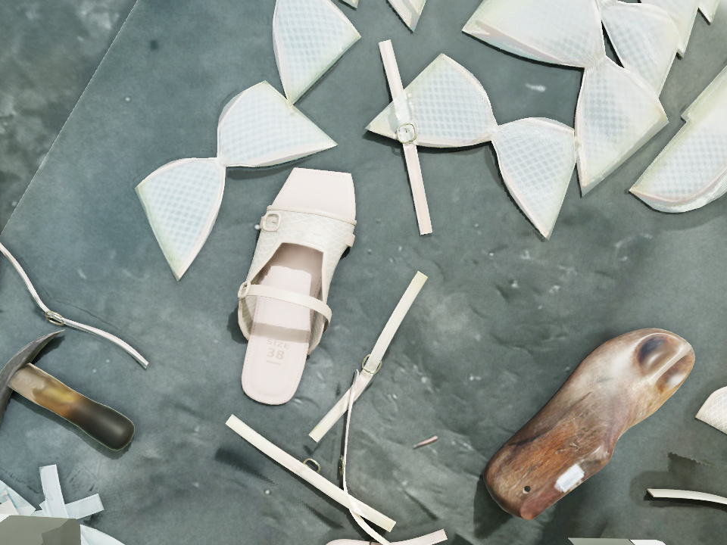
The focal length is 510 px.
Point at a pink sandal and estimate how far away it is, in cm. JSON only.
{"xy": [290, 253], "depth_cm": 53.1}
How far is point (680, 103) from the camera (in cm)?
52.9
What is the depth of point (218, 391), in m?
0.547
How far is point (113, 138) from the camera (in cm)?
53.0
